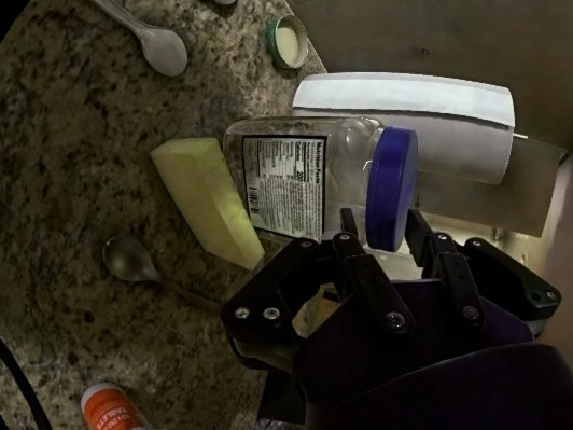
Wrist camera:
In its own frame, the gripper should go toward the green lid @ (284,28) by 8.9 cm left and 18.4 cm up.
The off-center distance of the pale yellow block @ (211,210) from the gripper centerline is 11.6 cm left.
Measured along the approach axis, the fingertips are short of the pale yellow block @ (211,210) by 0.7 cm.
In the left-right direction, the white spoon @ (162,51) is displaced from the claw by 15.7 cm left.
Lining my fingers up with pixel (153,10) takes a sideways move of 17.0 cm left.
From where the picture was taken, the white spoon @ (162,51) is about 13.2 cm away.
